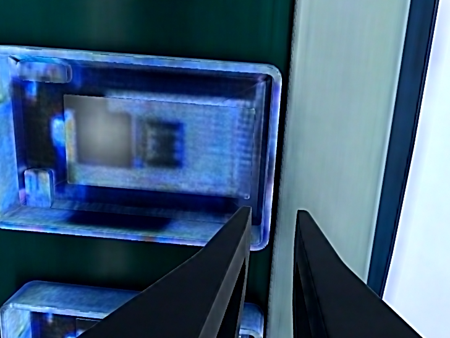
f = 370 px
Robot self-check: advance 120 millimetres in gripper direction; still short of the spot at (x=10, y=73)? Write 1 for yes and 0 for no.
0
Along the approach direction, how far must the gripper still advance to reach the spot at (x=52, y=207)? Reply in plain English.
Along the gripper's pointing direction, the spot at (x=52, y=207) lies ahead of the fingertips by 34 millimetres.
What's the left-right separation from the fingertips to the spot at (x=10, y=73)? Reply in plain English.
The left/right gap between the gripper fingers and the spot at (x=10, y=73) measures 108 millimetres left.
Which way must you shift to be aligned with the spot at (x=52, y=207): left or right? Reply in plain English.
Relative to my fingers, the spot at (x=52, y=207) is on my left.
